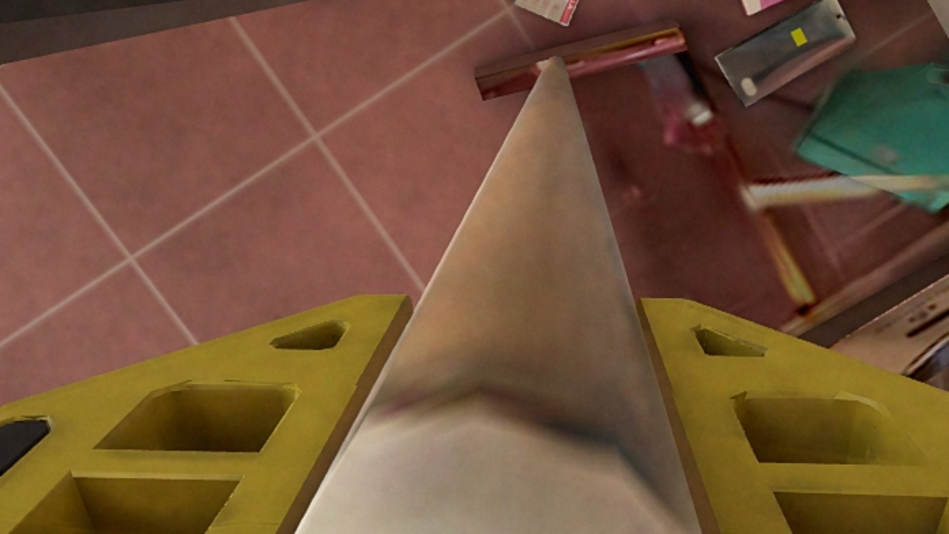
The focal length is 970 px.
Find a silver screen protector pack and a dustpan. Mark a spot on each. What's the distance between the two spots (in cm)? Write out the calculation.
Silver screen protector pack: at (813, 46), depth ~ 128.9 cm
Dustpan: at (899, 146), depth ~ 125.7 cm
Offset in the image plane ~ 16.7 cm
Depth offset = 128.9 - 125.7 = 3.2 cm
Straight-line distance = sqrt(offset in the image plane**2 + depth offset**2) = sqrt(16.7**2 + 3.2**2) = 17.0 cm
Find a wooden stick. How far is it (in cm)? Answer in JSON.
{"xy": [552, 480], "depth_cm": 4.3}
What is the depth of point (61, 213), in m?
1.318
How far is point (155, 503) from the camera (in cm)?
6.2
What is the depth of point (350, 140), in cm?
130.6
